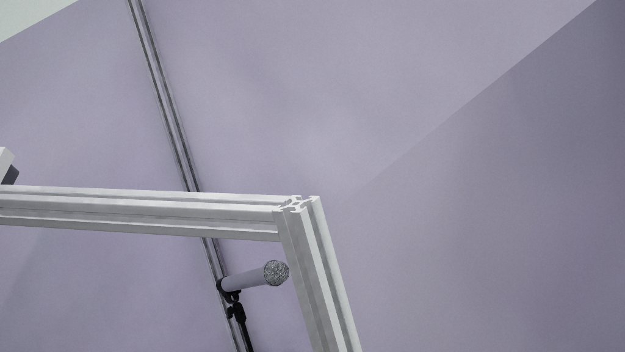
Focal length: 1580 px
<question>The grey microphone at (278,271) is how far from the black microphone stand at (242,318)? Roughly is fine.</question>
<answer>0.2 m</answer>
<question>Pixel (354,281) is how far from pixel (27,271)? Roughly is fine.</question>
<answer>1.4 m</answer>
<question>Pixel (552,205) is how far from pixel (425,291)? Roughly is fine.</question>
<answer>0.3 m</answer>
<question>Pixel (619,344) is how far from pixel (256,125)? Roughly is fine.</question>
<answer>1.1 m</answer>
